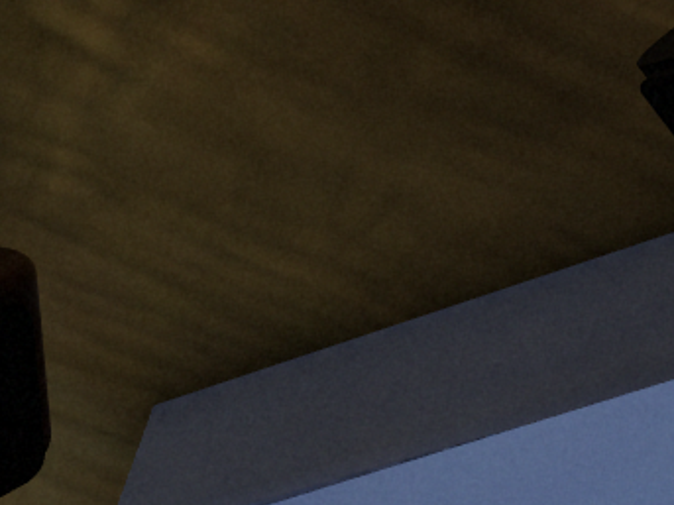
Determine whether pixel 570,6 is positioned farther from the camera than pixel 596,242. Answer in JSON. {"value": false}
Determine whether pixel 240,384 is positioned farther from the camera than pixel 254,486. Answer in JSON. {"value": true}
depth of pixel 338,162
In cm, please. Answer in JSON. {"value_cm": 24.5}
